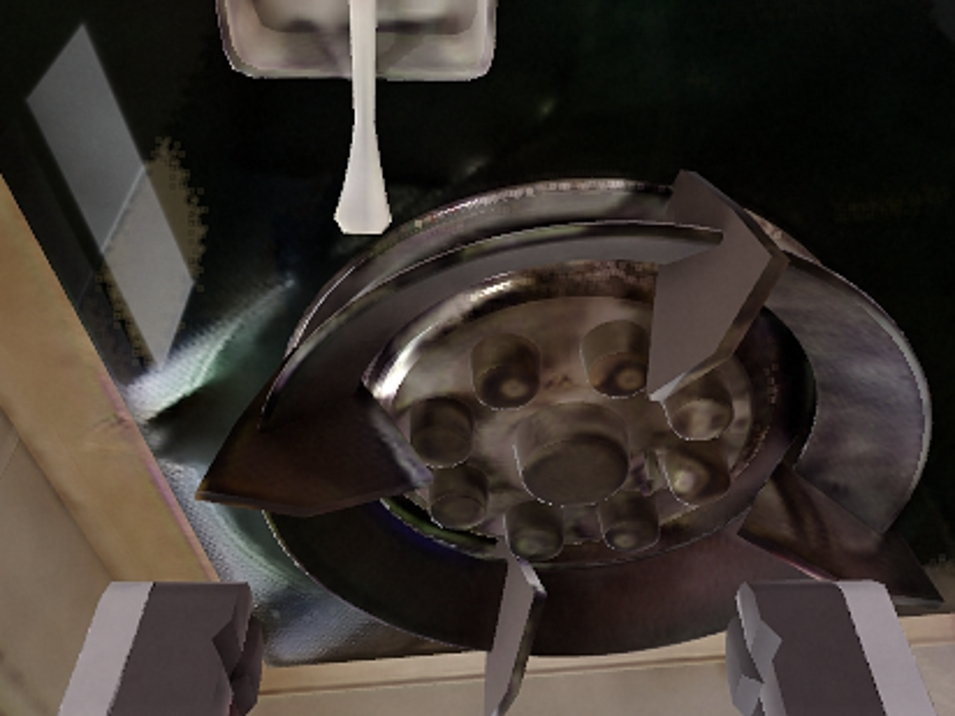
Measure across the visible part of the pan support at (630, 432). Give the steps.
Actual size ~ 23.6 cm
Opposite edges: (266, 522), (920, 362)
Size in the image = sqrt((920 - 266)**2 + (522 - 362)**2) = 673 px
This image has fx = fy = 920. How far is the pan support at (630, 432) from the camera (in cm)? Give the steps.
Depth = focal length * actual size / size in the image = 920 * 23.6 / 673 = 32.3 cm
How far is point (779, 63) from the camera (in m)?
0.278
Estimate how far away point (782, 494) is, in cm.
35.2
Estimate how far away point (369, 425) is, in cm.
32.3
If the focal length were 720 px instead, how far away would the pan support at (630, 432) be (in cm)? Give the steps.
Depth = focal length * actual size / size in the image = 720 * 23.6 / 673 = 25.2 cm
